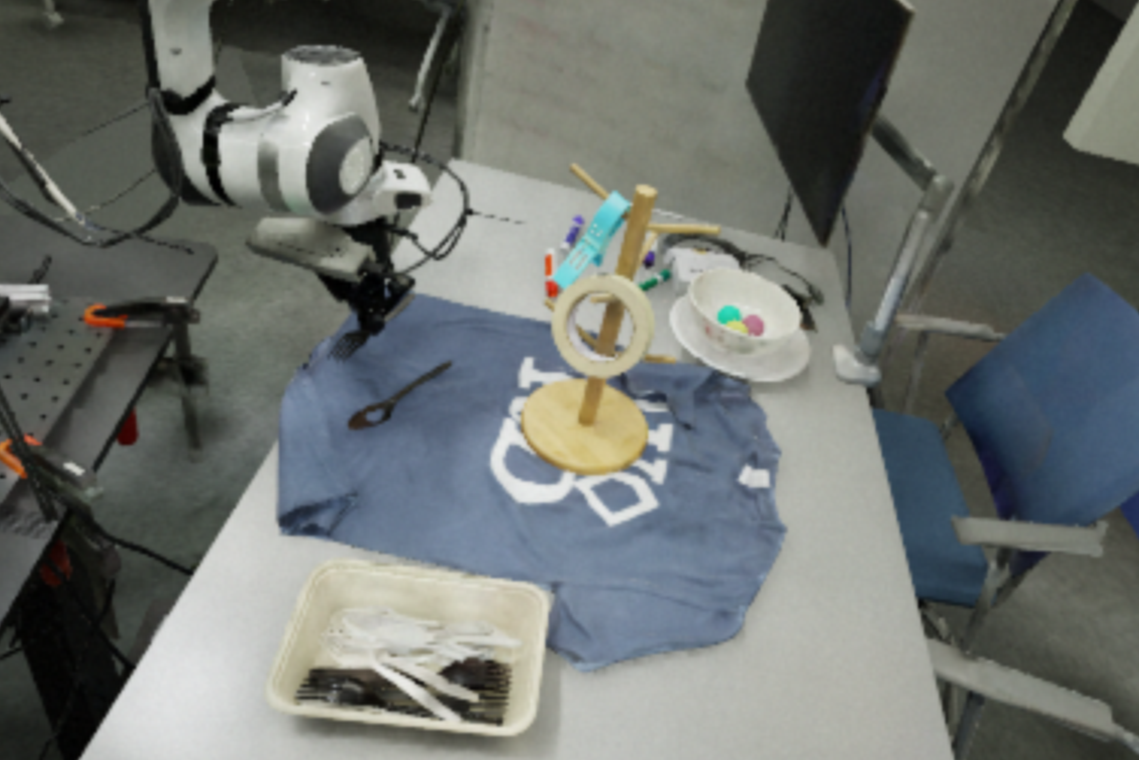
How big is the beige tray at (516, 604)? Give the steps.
Physical size: about 22.1 cm
Opposite edges: (285, 632), (542, 664)
Apparent size = sqrt((542 - 285)^2 + (664 - 632)^2) = 259 px
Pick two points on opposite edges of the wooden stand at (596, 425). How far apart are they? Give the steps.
Physical size: about 16.3 cm
Opposite edges: (521, 425), (647, 425)
Apparent size = 647 - 521 = 126 px
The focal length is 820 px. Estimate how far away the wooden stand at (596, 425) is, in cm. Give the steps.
Depth = focal length * physical size / apparent size = 820 * 16.3 / 126 = 106.1 cm
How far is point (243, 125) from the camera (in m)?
0.754
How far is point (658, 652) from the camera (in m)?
0.826
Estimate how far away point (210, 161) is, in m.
0.748
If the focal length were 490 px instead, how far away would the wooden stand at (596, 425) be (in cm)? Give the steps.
Depth = focal length * physical size / apparent size = 490 * 16.3 / 126 = 63.4 cm
